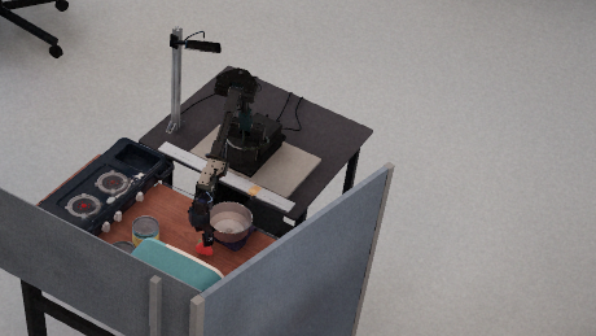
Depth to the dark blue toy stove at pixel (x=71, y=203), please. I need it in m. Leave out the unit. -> 2.46
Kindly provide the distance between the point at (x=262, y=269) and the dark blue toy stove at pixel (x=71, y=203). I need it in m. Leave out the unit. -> 0.57
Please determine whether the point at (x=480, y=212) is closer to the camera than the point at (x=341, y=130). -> no
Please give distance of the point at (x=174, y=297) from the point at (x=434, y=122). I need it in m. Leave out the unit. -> 2.23
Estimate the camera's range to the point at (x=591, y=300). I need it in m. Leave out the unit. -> 3.43
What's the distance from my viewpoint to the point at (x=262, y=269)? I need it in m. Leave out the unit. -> 2.22
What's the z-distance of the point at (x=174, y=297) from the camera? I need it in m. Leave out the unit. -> 2.15
